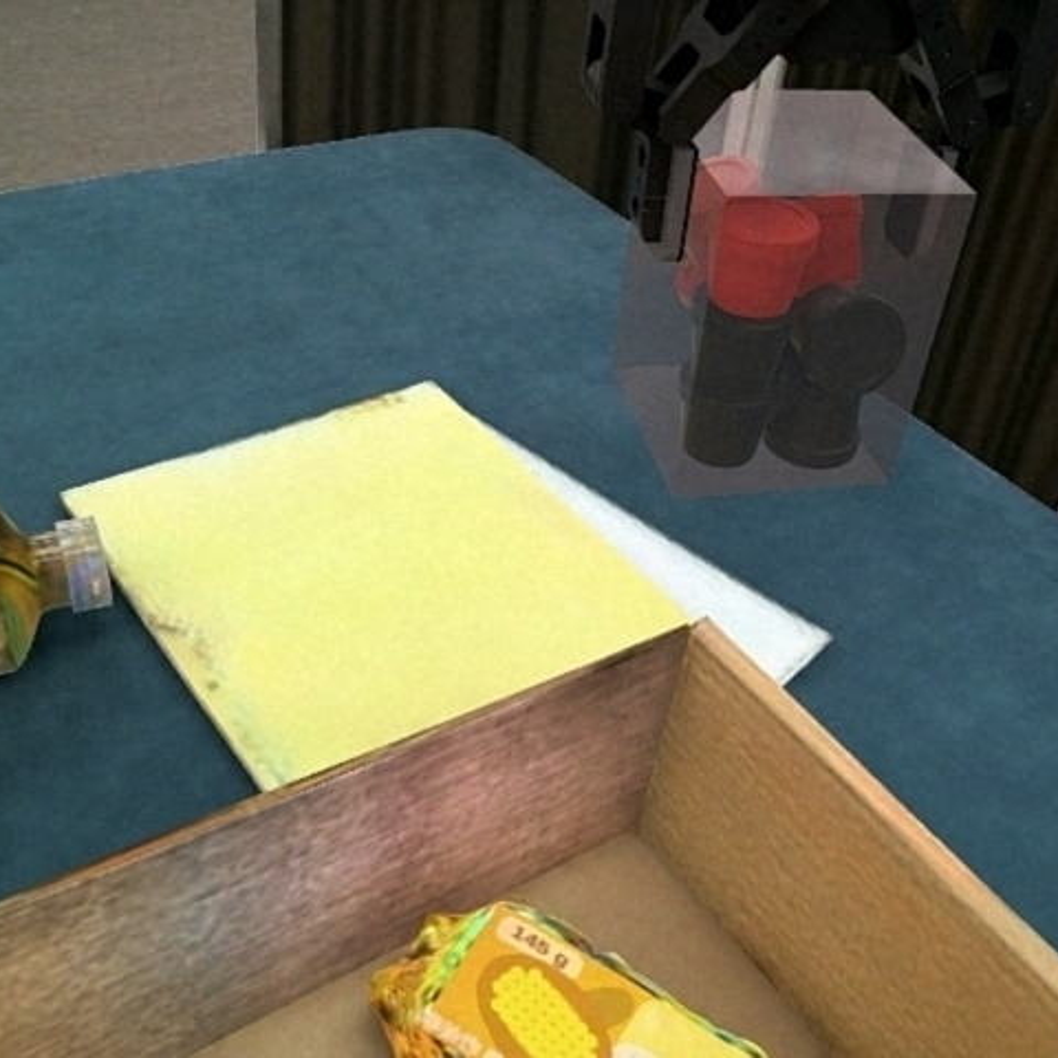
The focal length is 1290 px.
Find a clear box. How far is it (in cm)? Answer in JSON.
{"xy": [781, 261], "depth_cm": 37.4}
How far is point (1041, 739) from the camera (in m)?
0.595
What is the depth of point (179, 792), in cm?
51.5
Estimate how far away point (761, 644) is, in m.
0.620
